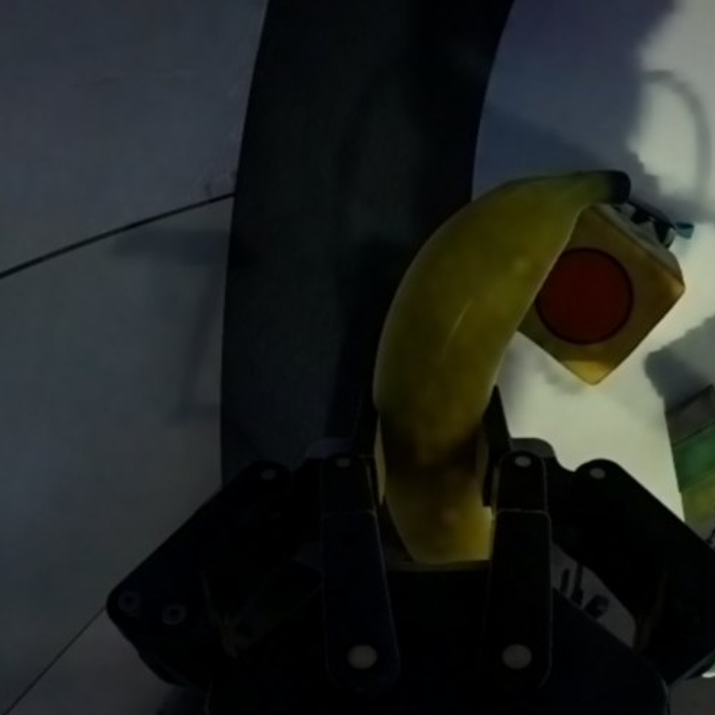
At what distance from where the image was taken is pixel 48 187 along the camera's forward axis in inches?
30.95

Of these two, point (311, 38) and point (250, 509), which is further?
point (311, 38)

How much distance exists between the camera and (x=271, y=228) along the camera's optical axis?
1.357 meters

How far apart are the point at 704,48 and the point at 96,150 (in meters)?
1.007

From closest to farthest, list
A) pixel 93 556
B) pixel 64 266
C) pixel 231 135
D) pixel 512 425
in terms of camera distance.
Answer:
pixel 512 425 < pixel 64 266 < pixel 231 135 < pixel 93 556

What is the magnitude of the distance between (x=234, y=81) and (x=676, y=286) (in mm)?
1230

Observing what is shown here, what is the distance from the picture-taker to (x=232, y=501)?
113 mm

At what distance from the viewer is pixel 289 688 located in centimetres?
7.4

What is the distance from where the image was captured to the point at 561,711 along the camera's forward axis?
2.49 inches

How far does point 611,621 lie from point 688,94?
1865 mm

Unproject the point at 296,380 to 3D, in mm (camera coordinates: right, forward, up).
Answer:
(-193, 1570, -74)

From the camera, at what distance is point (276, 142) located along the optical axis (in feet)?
4.046

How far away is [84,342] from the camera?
1.046 metres

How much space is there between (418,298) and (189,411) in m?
1.589

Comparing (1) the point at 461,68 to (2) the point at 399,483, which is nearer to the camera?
(2) the point at 399,483

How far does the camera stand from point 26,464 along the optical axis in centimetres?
97.6

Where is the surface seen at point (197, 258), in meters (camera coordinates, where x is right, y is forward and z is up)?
(-0.452, 1.329, 0.268)
